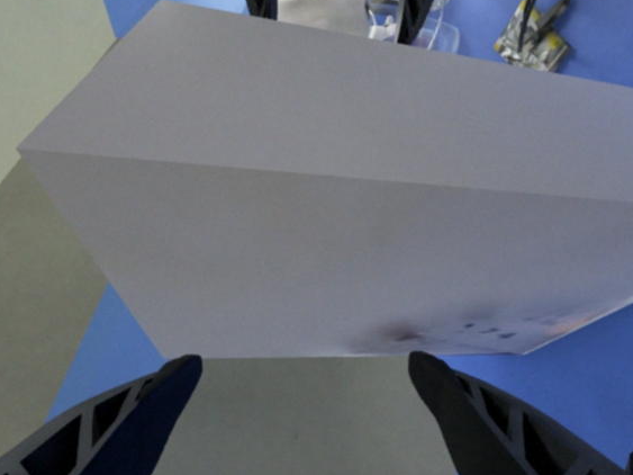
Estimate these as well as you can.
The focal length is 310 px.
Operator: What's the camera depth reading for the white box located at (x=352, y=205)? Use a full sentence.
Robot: The distance from the camera to the white box located at (x=352, y=205) is 0.109 m.
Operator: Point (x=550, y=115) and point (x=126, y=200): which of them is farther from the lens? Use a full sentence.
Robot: Depth comparison of point (x=550, y=115) and point (x=126, y=200): the farther is point (x=550, y=115).
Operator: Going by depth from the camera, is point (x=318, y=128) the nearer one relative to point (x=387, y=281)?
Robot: Yes.
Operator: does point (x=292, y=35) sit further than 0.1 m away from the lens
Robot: Yes.
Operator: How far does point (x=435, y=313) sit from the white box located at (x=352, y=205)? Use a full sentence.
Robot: The Euclidean distance from the white box located at (x=352, y=205) to point (x=435, y=313) measures 0.113 m.
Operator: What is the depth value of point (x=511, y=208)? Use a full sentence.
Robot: Point (x=511, y=208) appears at a camera distance of 0.116 m.
